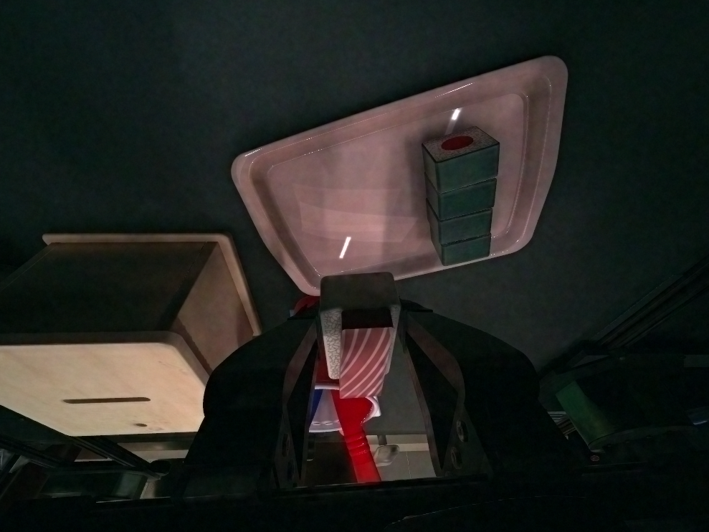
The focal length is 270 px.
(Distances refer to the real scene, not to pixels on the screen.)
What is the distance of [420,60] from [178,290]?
0.211 metres

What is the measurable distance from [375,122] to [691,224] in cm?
31.4

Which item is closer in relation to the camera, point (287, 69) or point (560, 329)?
point (287, 69)

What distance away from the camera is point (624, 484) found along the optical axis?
0.177ft

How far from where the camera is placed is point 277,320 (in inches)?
12.48

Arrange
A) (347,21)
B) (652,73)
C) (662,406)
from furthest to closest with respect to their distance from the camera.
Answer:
(662,406)
(652,73)
(347,21)

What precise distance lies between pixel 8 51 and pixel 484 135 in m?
0.272

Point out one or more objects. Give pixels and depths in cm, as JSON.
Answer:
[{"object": "green sushi roll", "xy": [458, 166], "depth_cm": 16.2}, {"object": "toy salmon slice", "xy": [363, 333], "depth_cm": 12.2}]

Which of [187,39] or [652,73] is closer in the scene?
[187,39]

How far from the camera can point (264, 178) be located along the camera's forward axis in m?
0.197

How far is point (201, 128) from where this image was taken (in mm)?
175

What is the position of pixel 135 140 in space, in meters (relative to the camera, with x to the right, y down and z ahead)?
(-0.147, -0.084, 0.178)

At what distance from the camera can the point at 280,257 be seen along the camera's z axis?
237mm

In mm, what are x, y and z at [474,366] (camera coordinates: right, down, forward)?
(31, 26, 71)

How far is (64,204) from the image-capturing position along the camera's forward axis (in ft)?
0.674

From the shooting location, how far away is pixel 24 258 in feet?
0.779

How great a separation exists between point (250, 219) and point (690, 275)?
459 millimetres

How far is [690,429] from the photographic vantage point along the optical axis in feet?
1.137
